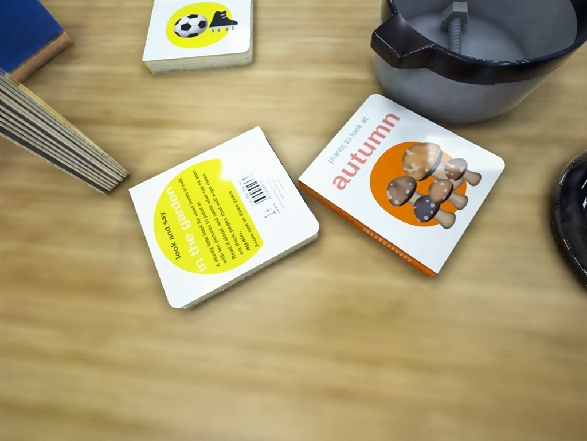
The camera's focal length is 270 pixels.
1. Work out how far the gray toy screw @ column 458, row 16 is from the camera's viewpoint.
21.1 cm
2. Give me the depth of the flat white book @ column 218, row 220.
17.1 cm
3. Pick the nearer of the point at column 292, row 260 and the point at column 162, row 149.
The point at column 292, row 260
